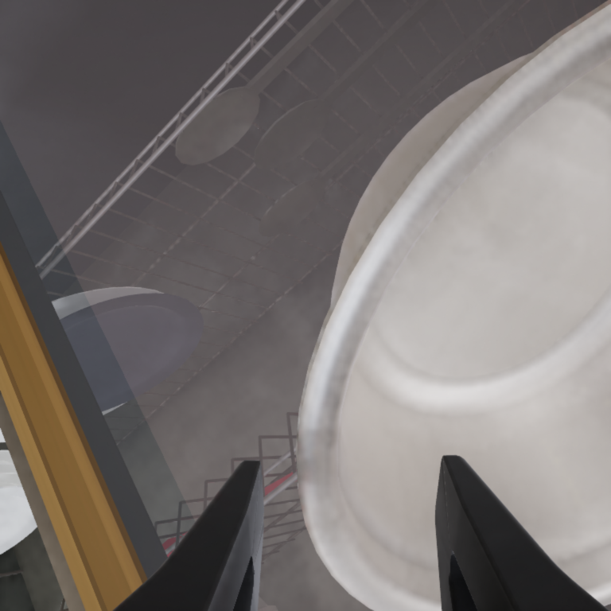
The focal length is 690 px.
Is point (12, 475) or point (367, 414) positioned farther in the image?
point (12, 475)

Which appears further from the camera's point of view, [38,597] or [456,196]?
[38,597]

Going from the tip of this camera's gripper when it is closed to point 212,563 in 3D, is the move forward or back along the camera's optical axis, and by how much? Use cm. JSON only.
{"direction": "back", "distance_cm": 3.3}

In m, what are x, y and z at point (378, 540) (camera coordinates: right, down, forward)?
(0.015, 0.049, 0.144)

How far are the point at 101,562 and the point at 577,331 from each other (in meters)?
0.287

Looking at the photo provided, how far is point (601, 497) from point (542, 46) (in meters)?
0.133

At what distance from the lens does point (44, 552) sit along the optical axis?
3.307 feet

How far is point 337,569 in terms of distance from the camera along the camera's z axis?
0.127 metres

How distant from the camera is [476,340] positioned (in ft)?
0.609

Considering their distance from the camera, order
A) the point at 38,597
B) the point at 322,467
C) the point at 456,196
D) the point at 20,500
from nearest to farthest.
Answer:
1. the point at 322,467
2. the point at 456,196
3. the point at 20,500
4. the point at 38,597

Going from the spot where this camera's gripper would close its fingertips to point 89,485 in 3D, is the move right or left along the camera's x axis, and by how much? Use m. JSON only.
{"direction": "left", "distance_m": 0.127}

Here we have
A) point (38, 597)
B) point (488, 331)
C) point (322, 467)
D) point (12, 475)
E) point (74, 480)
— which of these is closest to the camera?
point (322, 467)

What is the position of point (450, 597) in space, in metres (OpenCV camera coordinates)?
(0.021, 0.042, 0.100)

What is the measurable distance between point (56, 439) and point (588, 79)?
1.142 ft

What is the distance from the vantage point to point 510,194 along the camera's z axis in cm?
16.4

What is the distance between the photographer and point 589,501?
0.596 feet

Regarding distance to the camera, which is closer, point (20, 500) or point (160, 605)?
point (160, 605)

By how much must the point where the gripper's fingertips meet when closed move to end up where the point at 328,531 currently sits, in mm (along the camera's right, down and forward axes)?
(-3, 10, 7)

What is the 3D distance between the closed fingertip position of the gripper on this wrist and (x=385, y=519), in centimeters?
3.8

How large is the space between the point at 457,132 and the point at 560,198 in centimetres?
9.1

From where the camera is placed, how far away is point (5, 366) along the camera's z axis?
435mm

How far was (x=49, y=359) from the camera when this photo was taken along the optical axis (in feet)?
1.387

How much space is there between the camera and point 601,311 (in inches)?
7.74

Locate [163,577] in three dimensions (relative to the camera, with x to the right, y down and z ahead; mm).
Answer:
(-16, 31, 78)

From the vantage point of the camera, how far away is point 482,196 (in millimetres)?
162

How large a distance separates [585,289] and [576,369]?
0.025 meters
